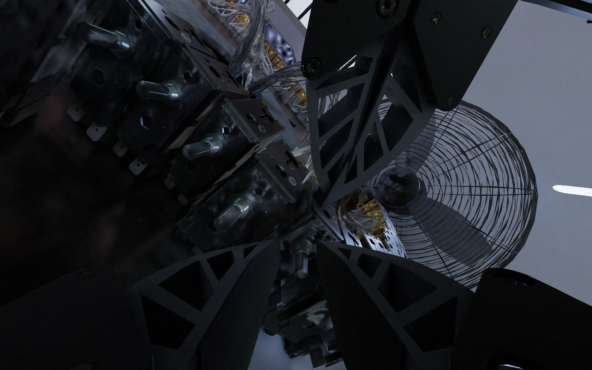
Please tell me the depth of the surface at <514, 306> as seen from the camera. About 3.2 cm from the camera.
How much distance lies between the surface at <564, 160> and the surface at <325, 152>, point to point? They're about 123.1 cm apart.
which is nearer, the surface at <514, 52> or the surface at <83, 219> Closer: the surface at <83, 219>
